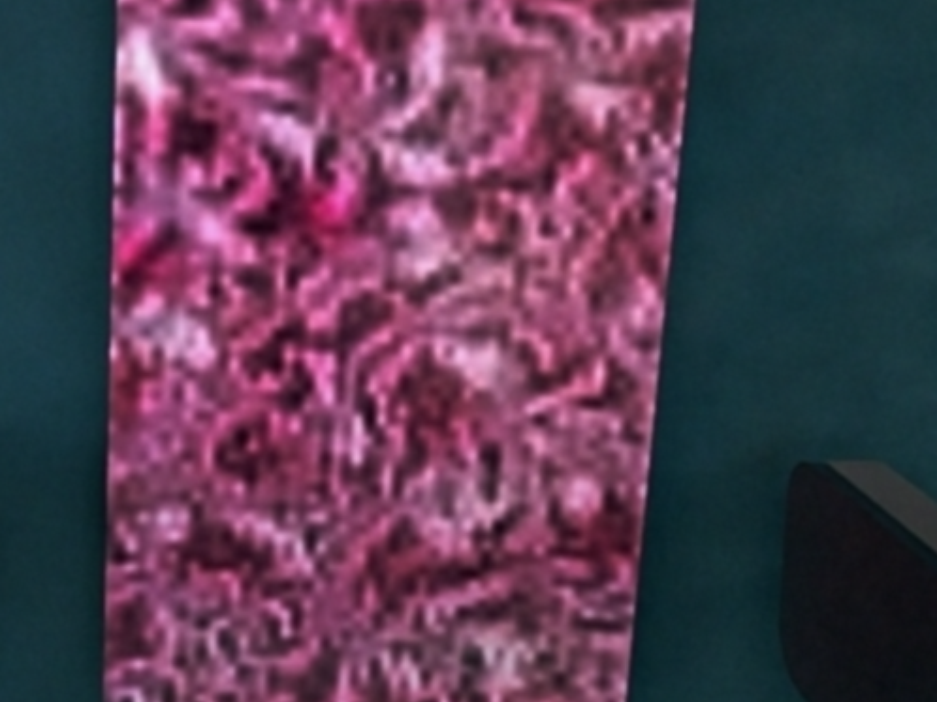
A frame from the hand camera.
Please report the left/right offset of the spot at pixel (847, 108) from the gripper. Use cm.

About 4.9cm to the right, I think.

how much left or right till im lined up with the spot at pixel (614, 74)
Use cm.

That's 2.5cm to the right.

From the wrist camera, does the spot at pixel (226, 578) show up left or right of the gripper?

Going by the photo, left.

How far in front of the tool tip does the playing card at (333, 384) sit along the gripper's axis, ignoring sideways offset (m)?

Approximately 0.006m.

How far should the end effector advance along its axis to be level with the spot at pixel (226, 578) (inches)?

I'd say 0.2in.

